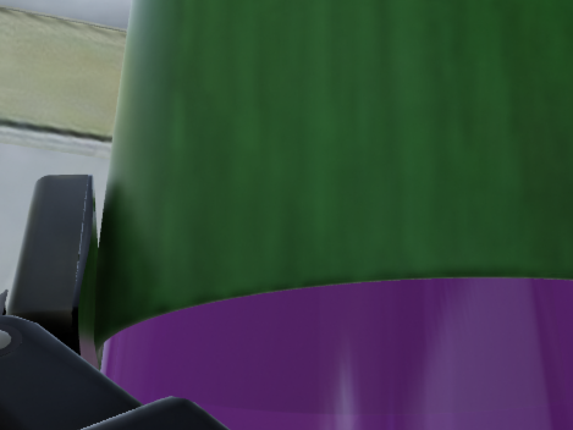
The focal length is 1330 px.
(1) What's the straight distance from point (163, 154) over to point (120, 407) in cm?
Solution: ~4.1 centimeters.
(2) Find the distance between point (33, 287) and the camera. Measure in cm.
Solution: ~12.6 centimeters.
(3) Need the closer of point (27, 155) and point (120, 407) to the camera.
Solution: Point (120, 407).
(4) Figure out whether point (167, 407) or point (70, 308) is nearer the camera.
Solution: Point (167, 407).
